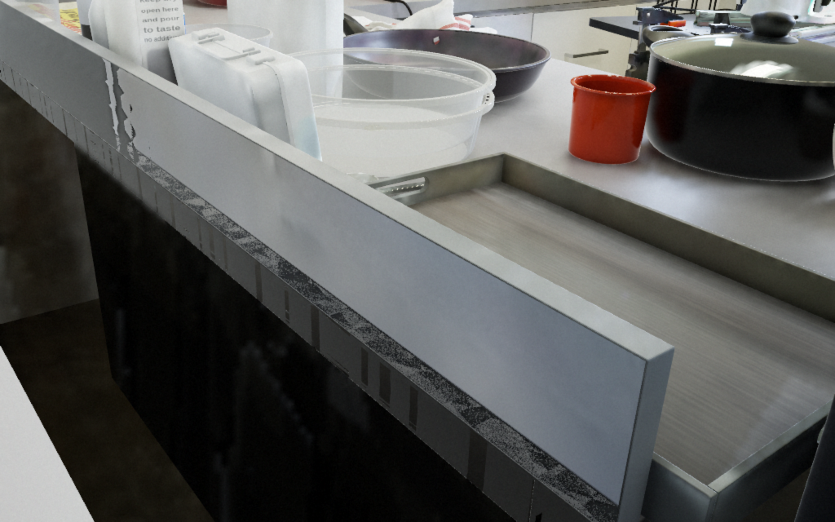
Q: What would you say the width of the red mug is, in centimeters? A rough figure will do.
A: 8 cm.
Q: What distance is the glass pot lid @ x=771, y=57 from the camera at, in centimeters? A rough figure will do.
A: 80 cm.
